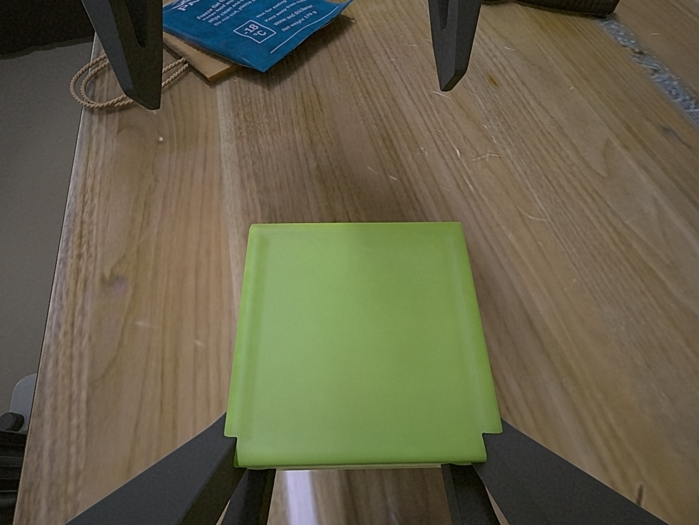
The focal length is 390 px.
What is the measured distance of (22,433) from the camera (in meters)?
0.654

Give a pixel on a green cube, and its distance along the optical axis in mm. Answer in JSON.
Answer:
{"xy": [317, 325], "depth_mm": 85}

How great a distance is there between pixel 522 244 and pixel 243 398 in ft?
0.708

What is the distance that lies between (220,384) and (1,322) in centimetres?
136.3

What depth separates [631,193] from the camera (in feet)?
0.862

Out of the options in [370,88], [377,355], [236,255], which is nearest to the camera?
[377,355]

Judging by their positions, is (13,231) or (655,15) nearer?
(655,15)

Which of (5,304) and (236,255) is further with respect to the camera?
(5,304)

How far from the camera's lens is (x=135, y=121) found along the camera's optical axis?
307mm

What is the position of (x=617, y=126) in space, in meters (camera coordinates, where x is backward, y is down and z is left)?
(-0.294, -0.103, -0.202)

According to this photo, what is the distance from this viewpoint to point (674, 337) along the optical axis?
21.4 centimetres

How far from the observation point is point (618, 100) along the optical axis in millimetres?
308

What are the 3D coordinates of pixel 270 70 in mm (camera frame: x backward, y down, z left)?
(-335, -164, 68)

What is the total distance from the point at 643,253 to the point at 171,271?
29.1 cm

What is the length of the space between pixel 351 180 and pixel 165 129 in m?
0.153

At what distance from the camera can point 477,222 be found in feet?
0.833

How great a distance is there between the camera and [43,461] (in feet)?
0.624

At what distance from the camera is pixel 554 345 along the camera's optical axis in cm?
21.3
